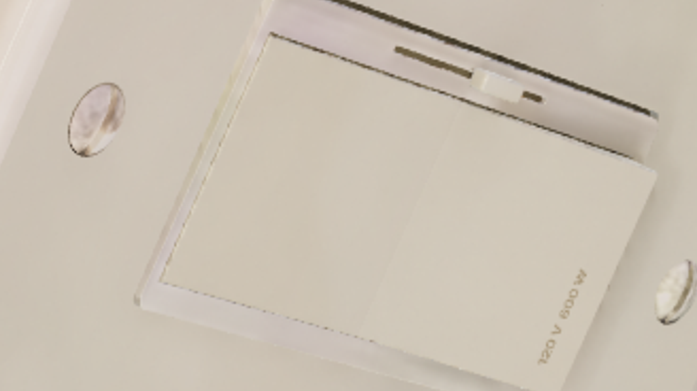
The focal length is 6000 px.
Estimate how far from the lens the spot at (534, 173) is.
about 56.3 cm
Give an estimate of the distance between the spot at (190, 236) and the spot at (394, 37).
about 2.8 cm
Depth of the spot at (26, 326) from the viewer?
about 51.9 cm
